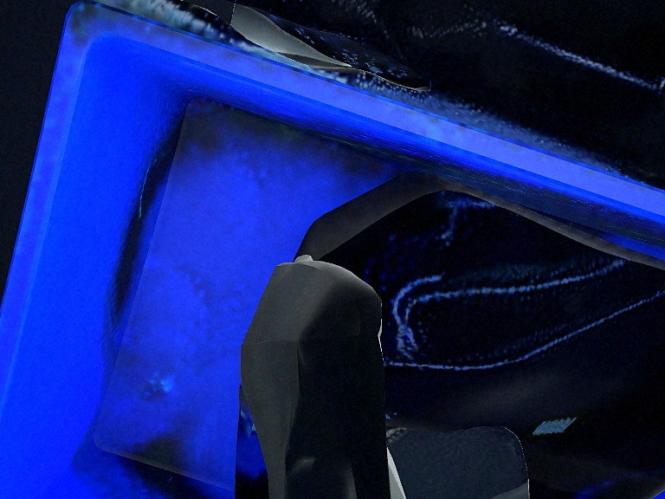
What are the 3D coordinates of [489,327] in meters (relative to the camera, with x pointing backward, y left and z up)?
(-0.464, -0.097, -0.048)

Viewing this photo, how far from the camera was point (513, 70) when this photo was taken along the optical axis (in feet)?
1.886

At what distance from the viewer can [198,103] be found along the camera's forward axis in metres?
0.617

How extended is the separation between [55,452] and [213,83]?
12.10 inches

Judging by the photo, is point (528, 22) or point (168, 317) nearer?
point (528, 22)

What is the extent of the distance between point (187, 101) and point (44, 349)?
236mm

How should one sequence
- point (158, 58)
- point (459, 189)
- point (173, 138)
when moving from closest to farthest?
point (158, 58)
point (459, 189)
point (173, 138)

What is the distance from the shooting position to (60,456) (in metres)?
0.583

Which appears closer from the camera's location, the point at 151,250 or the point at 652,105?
the point at 652,105

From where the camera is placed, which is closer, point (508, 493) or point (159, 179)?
point (508, 493)

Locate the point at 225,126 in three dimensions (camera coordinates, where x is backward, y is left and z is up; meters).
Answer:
(-0.620, 0.089, 0.102)

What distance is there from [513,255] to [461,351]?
69mm

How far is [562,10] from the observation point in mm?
564

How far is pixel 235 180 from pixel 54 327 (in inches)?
8.16

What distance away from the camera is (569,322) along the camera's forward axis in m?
0.472

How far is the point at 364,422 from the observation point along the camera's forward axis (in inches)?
3.30

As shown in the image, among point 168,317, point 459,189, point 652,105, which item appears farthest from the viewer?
point 168,317

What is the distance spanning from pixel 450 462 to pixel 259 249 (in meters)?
0.236

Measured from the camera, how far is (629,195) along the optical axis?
41.5 cm

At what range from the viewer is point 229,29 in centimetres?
51.6

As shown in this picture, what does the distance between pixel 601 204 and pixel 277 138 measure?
0.278 meters

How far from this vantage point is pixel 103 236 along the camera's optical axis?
0.513m

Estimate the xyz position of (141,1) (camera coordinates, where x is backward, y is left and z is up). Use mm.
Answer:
(-514, 131, 170)
